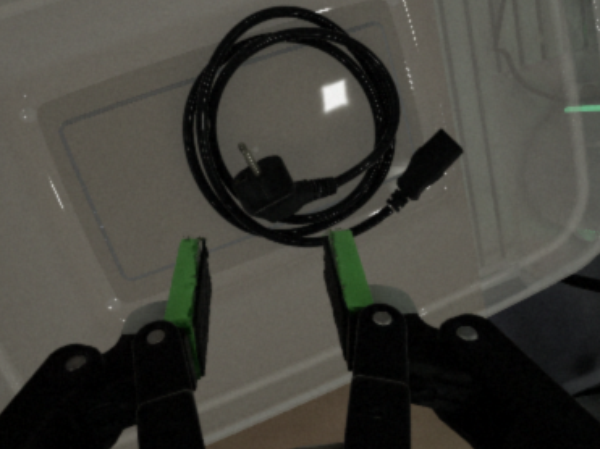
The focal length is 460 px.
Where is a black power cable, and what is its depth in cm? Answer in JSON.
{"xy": [267, 199], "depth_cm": 28.8}
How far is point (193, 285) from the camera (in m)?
0.134
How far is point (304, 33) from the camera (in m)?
0.292
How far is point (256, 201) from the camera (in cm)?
28.6
